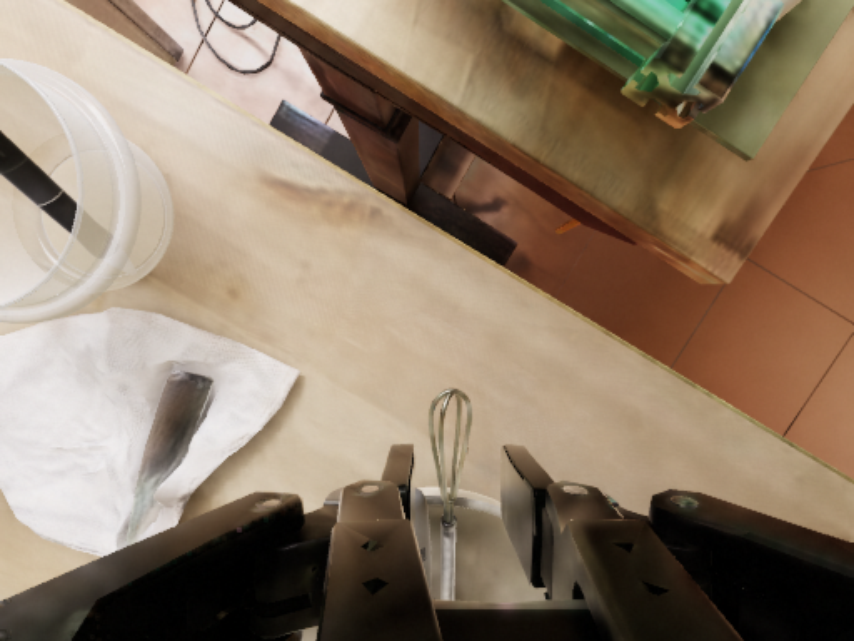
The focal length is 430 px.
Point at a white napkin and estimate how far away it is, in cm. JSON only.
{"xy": [92, 398], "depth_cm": 21.7}
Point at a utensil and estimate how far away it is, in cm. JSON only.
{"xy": [160, 443], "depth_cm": 20.8}
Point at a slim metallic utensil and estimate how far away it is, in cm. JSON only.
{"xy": [451, 498], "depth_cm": 16.2}
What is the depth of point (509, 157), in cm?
27.5
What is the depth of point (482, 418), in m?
0.220
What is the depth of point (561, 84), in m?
0.251
